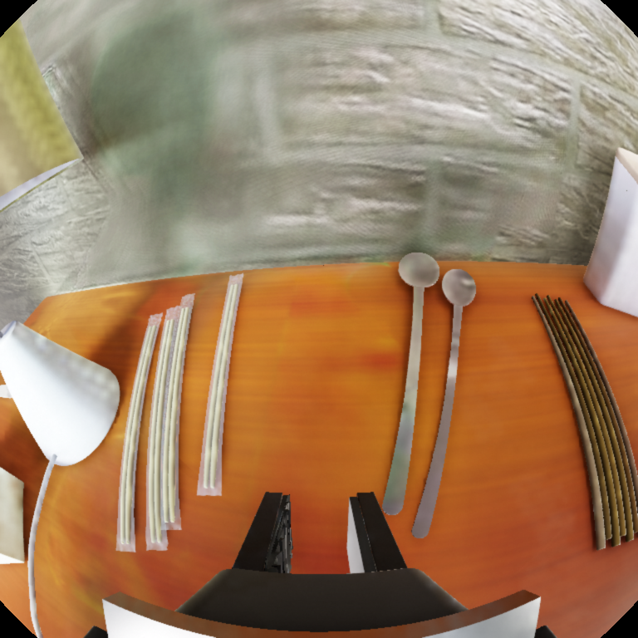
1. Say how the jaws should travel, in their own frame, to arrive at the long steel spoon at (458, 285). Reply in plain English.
Expressed in the hand's own frame, the displacement to the long steel spoon at (458, 285) is 13.0 centimetres to the right, 12.4 centimetres up and 14.5 centimetres forward.
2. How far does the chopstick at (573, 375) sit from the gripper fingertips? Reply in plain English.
The chopstick at (573, 375) sits 20.3 centimetres from the gripper's fingertips.
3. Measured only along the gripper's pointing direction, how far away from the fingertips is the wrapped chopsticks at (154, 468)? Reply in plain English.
The remaining forward travel before the fingers are even with the wrapped chopsticks at (154, 468) is 5.5 centimetres.
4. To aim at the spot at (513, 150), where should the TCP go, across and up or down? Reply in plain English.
In the wrist camera view, aligning the jaws with the spot at (513, 150) takes a move of 19.3 centimetres to the right and 25.6 centimetres up.
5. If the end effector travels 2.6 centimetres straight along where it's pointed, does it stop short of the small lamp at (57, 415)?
yes
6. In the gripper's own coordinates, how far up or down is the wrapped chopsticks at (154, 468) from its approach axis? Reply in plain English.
The gripper's vertical error to the wrapped chopsticks at (154, 468), expressed in its own frame, is 1.0 centimetres down.
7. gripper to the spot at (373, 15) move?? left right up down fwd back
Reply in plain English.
The move that takes the tool tip to the spot at (373, 15), in its own frame, is 4.5 centimetres to the right, 33.7 centimetres up and 2.4 centimetres forward.
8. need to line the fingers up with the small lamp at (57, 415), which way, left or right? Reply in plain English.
In this image, the small lamp at (57, 415) sits on the gripper's left.
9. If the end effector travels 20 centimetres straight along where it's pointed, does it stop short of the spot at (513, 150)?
no
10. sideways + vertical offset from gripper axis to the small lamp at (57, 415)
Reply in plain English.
Aligning the claw with the small lamp at (57, 415) in the gripper's own frame takes 18.6 centimetres to the left and 1.5 centimetres up.
